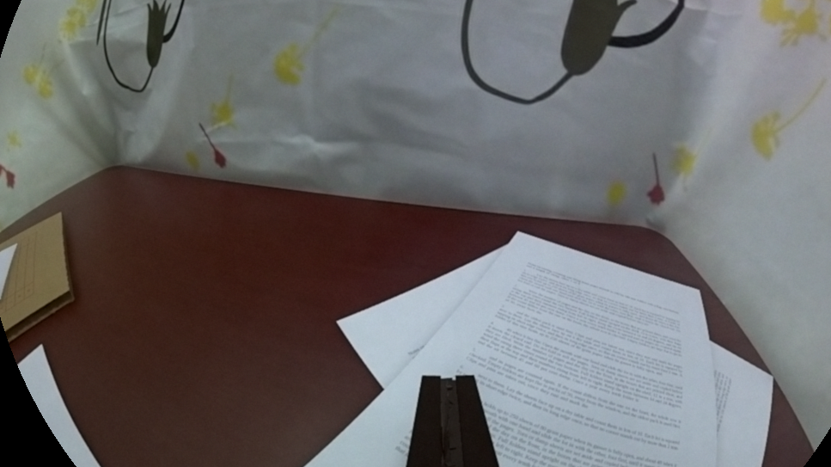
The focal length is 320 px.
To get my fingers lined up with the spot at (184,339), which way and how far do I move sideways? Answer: 0.18 m left
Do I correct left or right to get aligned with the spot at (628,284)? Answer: right
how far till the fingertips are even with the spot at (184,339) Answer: 0.06 m
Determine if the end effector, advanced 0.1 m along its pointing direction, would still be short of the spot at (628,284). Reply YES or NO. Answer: YES
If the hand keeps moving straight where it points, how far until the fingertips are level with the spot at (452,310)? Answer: 0.13 m
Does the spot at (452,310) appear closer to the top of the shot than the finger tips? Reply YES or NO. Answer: YES
